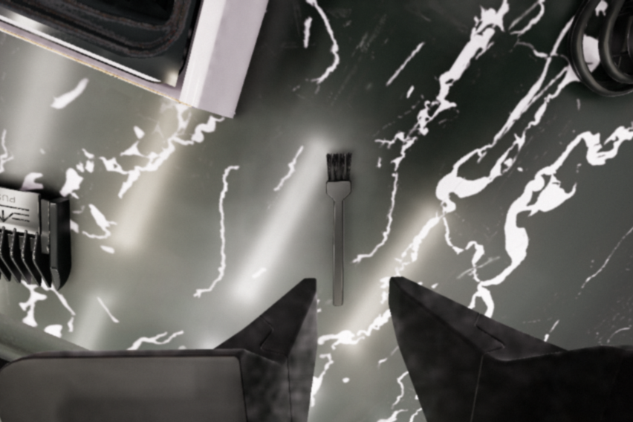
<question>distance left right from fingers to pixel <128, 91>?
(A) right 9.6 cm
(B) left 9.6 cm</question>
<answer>(B) left 9.6 cm</answer>
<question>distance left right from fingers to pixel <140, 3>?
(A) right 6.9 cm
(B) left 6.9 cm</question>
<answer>(B) left 6.9 cm</answer>
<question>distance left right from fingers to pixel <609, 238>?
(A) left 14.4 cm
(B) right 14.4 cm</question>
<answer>(B) right 14.4 cm</answer>
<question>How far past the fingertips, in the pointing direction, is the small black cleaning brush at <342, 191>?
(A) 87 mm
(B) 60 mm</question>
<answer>(B) 60 mm</answer>
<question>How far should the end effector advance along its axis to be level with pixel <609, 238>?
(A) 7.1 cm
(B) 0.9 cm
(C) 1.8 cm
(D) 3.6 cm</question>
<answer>(A) 7.1 cm</answer>
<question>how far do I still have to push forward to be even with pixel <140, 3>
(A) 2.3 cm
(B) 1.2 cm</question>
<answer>(A) 2.3 cm</answer>
